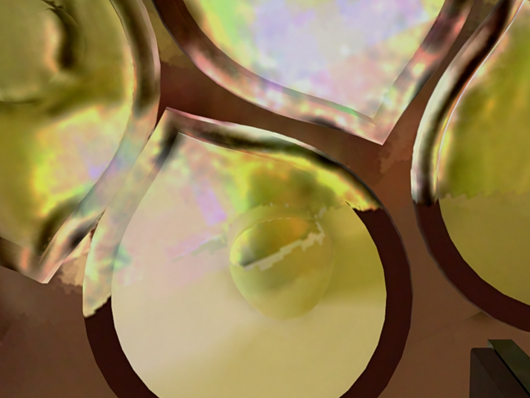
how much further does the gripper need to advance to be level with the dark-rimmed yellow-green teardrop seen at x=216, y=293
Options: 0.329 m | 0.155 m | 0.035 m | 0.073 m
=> 0.035 m
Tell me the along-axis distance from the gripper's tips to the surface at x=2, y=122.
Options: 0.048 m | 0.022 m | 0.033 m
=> 0.033 m
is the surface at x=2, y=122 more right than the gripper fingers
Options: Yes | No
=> No
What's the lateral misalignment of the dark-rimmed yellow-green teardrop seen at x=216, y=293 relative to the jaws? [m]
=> 0.007 m left
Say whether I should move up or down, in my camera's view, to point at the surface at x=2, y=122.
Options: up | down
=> up
